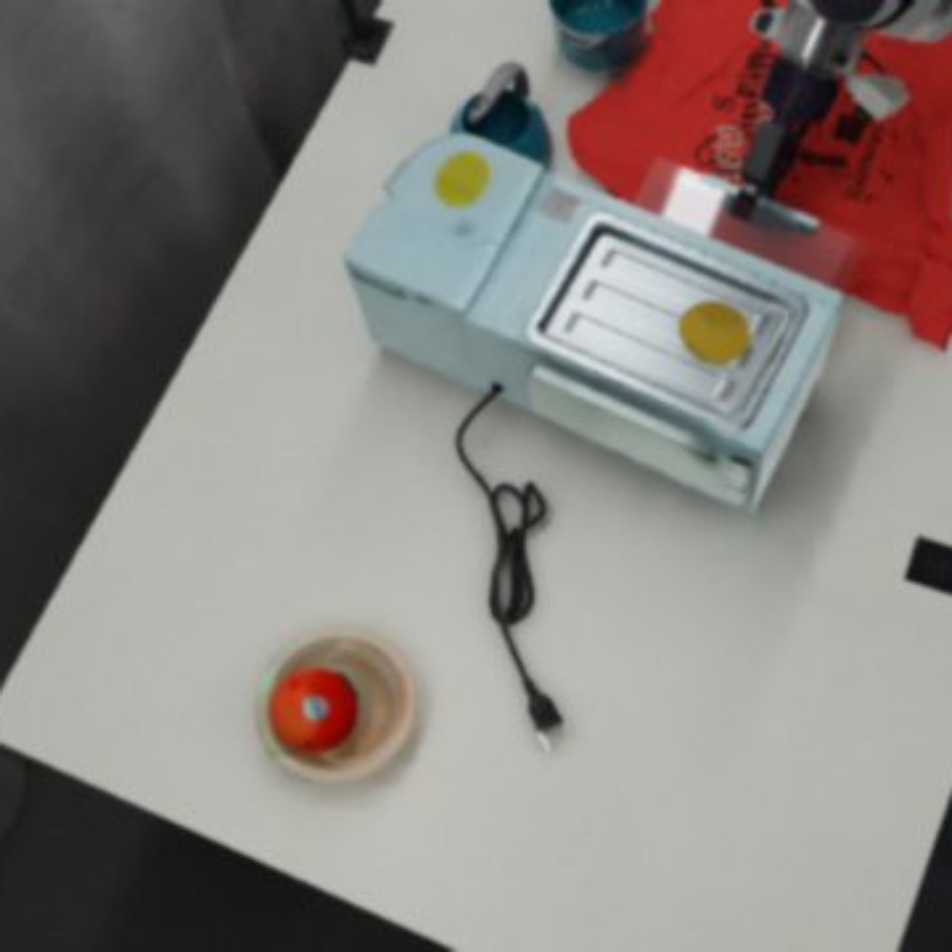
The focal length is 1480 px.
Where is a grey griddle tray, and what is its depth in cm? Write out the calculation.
Position in the image: (593, 313)
Endpoints: (558, 270), (779, 369)
Size in the image = √((779 - 558)² + (369 - 270)²) = 242 px
True size ≈ 23.0 cm
Depth = focal length × true size / size in the image = 1480 × 23.0 / 242 = 140.7 cm
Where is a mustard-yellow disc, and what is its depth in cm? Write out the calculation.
Position in the image: (728, 329)
Endpoints: (690, 307), (740, 356)
Size in the image = √((740 - 690)² + (356 - 307)²) = 70 px
True size ≈ 6.8 cm
Depth = focal length × true size / size in the image = 1480 × 6.8 / 70 = 143.8 cm
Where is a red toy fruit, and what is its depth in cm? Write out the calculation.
Position in the image: (310, 717)
Endpoints: (269, 708), (357, 708)
Size in the image = 357 - 269 = 88 px
True size ≈ 8.3 cm
Depth = focal length × true size / size in the image = 1480 × 8.3 / 88 = 139.6 cm
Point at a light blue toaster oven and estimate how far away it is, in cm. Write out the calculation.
Position in the image: (461, 231)
Endpoints: (384, 182), (816, 382)
Size in the image = √((816 - 384)² + (382 - 182)²) = 476 px
True size ≈ 46.1 cm
Depth = focal length × true size / size in the image = 1480 × 46.1 / 476 = 143.3 cm
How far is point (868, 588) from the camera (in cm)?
149.2
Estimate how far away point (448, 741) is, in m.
1.464
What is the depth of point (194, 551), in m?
1.551
